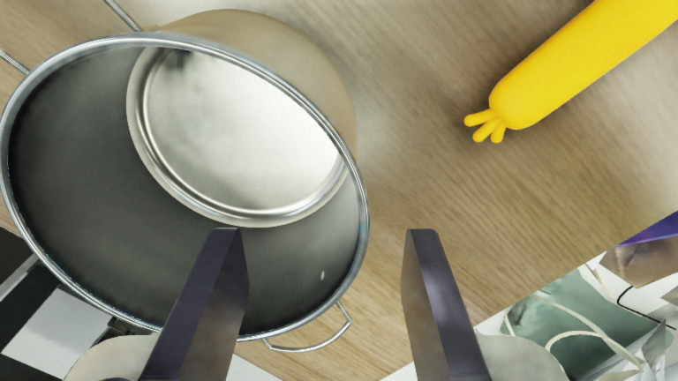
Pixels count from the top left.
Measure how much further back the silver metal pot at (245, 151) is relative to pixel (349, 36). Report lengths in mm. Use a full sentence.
The distance from the camera to the silver metal pot at (245, 151) minus the distance to pixel (349, 36) comes out to 24mm.

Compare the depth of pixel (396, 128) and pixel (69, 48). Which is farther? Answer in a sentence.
In terms of distance to the camera, between pixel (396, 128) and pixel (69, 48) the larger belongs to pixel (396, 128).

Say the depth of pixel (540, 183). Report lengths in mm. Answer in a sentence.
Relative to the camera, pixel (540, 183) sits at a depth of 167mm.

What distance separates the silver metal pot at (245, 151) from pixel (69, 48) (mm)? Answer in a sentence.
The segment joining the silver metal pot at (245, 151) and pixel (69, 48) has a length of 86mm.

